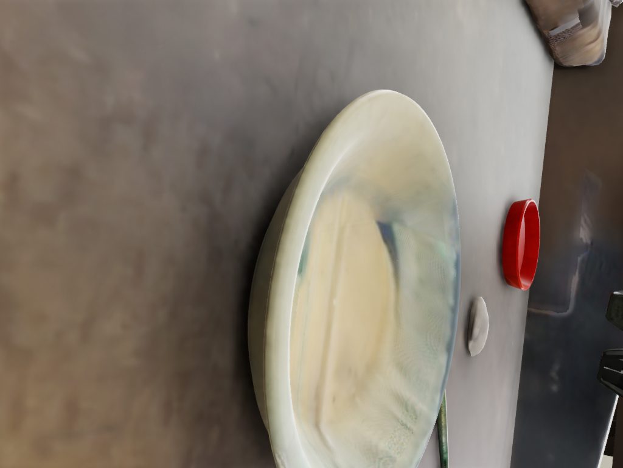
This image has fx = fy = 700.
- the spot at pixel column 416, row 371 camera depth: 0.238 m.
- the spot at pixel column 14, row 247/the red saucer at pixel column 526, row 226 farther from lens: The red saucer at pixel column 526, row 226.
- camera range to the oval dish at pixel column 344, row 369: 0.215 m.
